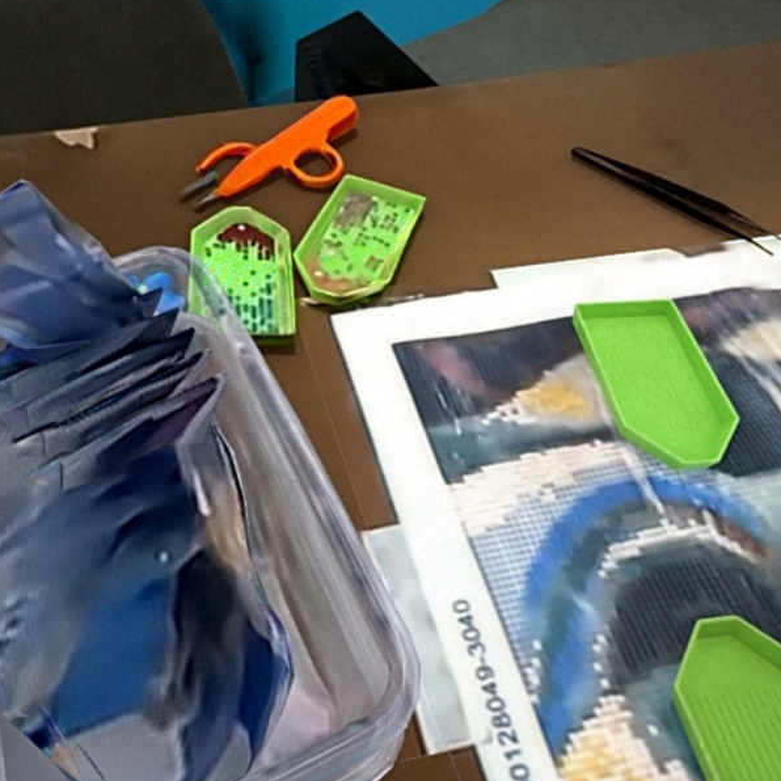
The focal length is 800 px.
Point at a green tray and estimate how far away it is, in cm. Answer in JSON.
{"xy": [349, 239], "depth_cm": 41.4}
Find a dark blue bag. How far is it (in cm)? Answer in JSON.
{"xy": [194, 440], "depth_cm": 23.8}
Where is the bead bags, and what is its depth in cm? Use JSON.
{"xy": [45, 286], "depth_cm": 22.7}
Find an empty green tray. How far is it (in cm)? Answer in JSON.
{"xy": [650, 383], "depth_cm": 35.6}
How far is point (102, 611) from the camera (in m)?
0.20
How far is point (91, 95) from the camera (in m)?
0.77
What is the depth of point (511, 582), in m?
0.30
